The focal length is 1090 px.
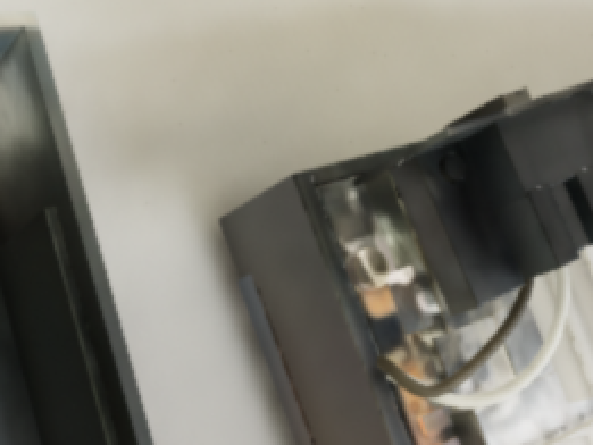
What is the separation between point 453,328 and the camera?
0.766 ft

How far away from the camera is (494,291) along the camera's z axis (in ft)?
0.718

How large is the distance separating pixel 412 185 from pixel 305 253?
0.103 ft

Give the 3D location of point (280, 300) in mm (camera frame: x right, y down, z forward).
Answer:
(-3, 18, 252)

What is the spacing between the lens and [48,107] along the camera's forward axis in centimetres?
20.2

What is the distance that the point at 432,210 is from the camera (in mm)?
218

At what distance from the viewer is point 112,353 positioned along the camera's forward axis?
19.6cm

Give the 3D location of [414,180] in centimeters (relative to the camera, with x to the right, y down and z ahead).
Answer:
(2.4, -0.9, 22.0)

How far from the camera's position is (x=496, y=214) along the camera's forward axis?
0.737ft

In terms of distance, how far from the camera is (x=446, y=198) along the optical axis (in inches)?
8.63

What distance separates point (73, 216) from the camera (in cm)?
20.0

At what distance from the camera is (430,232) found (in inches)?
8.69

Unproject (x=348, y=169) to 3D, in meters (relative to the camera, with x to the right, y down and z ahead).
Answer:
(0.012, -0.012, 0.244)
